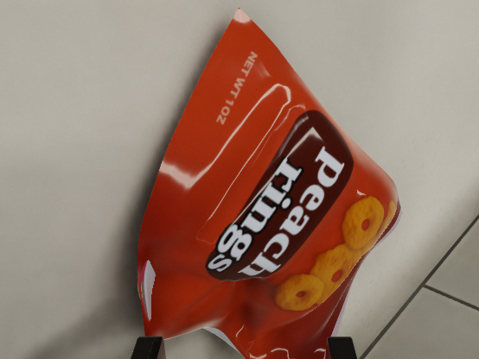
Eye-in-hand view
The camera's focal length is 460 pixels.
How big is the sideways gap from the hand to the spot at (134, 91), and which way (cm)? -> 4 cm to the left
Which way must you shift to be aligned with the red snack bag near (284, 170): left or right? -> Right
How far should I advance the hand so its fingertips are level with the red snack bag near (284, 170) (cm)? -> ~5 cm
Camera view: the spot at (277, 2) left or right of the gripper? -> Right
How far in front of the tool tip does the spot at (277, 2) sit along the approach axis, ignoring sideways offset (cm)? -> ~11 cm
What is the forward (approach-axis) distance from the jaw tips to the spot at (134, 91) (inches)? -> ~2 in
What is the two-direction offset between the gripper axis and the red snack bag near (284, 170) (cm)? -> 1 cm to the right, then 4 cm up
